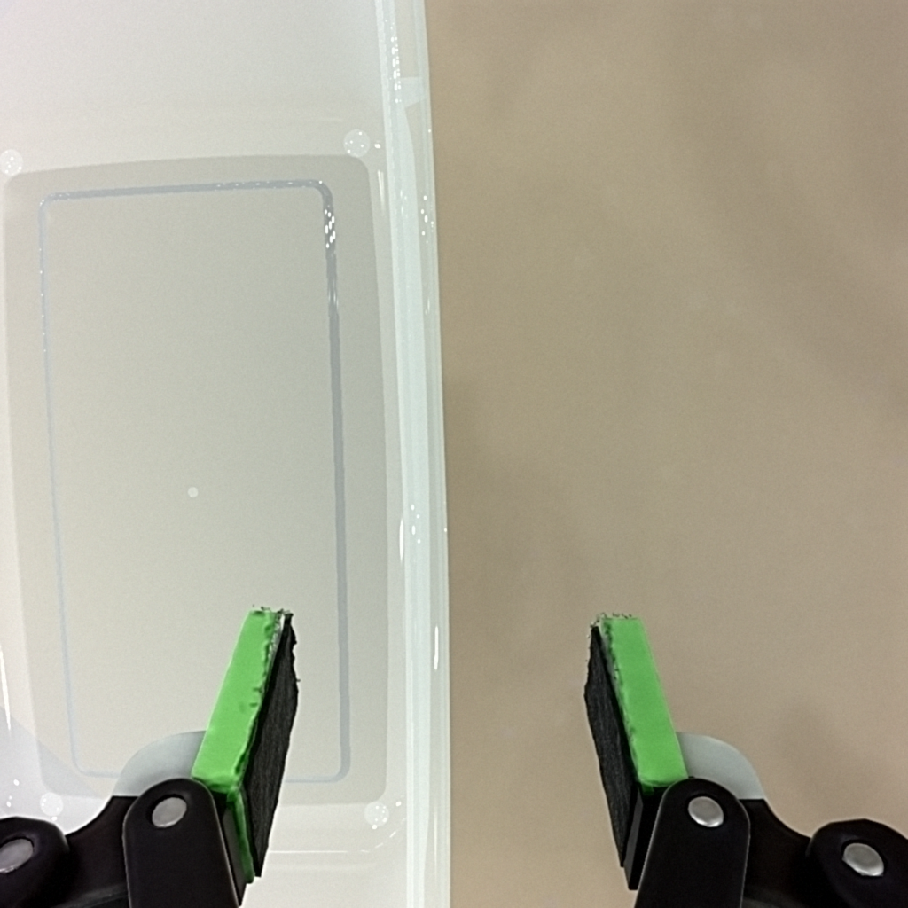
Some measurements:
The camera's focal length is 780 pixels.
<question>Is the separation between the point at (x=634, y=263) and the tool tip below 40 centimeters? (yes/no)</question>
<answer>Yes.</answer>
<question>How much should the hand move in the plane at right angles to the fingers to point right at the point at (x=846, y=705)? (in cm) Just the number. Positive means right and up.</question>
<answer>[+15, -11]</answer>
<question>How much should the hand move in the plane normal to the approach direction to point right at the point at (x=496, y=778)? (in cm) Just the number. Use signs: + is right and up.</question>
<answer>[+2, -15]</answer>
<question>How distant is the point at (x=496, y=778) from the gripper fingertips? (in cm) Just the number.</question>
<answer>17</answer>
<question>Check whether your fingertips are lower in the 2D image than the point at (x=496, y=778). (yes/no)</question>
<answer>No.</answer>
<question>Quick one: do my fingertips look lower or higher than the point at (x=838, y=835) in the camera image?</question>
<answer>Higher.</answer>
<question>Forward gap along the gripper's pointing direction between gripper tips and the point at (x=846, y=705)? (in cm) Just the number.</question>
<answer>9</answer>
